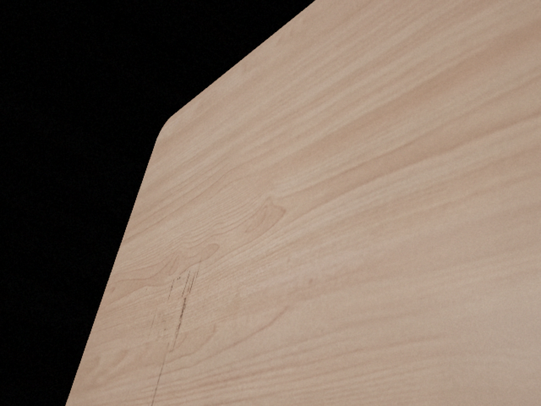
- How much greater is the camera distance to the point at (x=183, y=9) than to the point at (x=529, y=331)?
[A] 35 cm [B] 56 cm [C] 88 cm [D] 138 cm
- D
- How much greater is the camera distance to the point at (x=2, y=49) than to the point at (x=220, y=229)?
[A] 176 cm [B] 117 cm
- B
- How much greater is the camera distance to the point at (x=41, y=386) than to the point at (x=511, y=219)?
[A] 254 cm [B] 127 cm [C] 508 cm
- B
